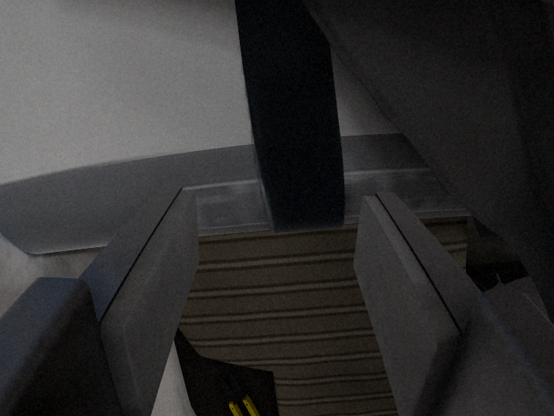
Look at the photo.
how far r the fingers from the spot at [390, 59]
2.6 in.

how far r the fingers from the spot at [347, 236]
9.4 in.

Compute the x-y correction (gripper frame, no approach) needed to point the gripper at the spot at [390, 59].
1.3 in right / 1.5 in up.

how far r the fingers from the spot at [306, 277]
9.7 in.

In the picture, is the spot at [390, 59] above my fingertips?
Yes.

